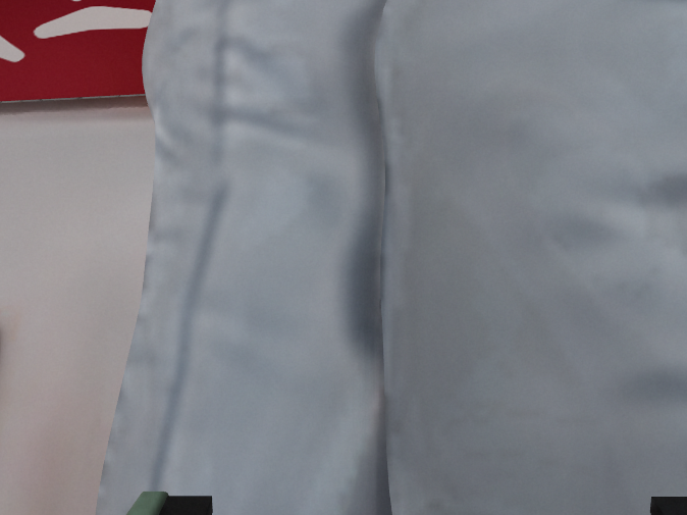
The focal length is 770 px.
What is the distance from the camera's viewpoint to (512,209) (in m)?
0.268

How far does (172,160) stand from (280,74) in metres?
0.068

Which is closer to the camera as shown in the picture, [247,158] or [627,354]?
[627,354]

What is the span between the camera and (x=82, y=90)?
936 millimetres

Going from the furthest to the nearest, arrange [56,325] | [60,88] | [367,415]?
[60,88] > [56,325] > [367,415]

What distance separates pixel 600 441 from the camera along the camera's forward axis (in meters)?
0.217

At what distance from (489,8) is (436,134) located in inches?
2.23

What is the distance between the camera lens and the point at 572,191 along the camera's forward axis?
250mm

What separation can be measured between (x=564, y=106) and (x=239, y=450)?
16.3cm

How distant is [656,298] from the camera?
0.718 ft

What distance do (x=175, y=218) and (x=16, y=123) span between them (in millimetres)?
687

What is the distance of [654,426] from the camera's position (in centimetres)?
20.9

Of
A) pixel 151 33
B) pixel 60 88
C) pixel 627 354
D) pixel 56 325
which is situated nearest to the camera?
pixel 627 354

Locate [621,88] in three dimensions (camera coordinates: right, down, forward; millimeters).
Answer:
(90, -55, 247)

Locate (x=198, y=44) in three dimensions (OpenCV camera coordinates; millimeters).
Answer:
(-74, -109, 394)

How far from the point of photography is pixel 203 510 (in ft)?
0.413

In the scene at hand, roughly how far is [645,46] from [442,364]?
0.123 metres

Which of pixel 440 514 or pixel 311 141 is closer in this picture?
pixel 440 514

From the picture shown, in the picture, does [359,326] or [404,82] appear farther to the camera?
[404,82]

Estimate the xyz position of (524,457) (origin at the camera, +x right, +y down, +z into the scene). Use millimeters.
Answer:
(54, 59, 227)

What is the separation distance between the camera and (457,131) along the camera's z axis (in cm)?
30.1

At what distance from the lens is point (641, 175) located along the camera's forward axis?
0.759 ft
